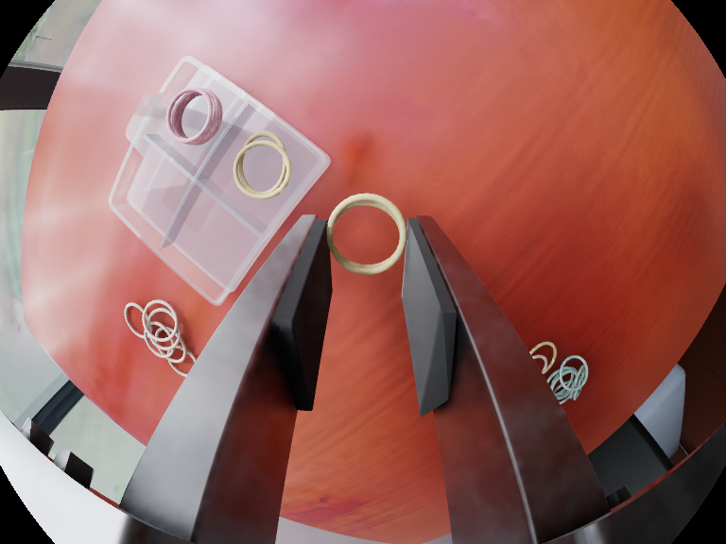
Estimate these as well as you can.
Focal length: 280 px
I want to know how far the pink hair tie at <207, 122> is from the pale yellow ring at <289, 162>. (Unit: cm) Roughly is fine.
3 centimetres
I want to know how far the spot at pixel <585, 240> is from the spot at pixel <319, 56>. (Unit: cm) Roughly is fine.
13 centimetres
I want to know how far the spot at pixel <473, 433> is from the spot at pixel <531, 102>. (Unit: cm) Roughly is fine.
11 centimetres
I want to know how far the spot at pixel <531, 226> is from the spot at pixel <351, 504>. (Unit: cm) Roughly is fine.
23 centimetres
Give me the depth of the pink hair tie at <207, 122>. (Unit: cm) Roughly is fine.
7 centimetres
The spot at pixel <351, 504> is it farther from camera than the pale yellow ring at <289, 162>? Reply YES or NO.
YES
